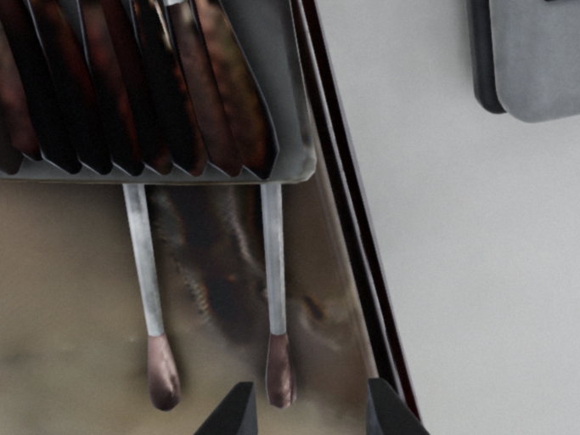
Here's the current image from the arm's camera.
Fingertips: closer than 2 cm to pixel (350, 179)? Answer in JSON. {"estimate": false}
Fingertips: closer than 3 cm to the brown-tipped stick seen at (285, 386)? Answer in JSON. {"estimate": true}
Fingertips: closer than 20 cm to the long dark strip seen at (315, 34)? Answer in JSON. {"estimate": true}
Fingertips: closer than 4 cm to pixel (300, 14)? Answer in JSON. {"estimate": false}
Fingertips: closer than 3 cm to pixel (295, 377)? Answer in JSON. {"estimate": true}
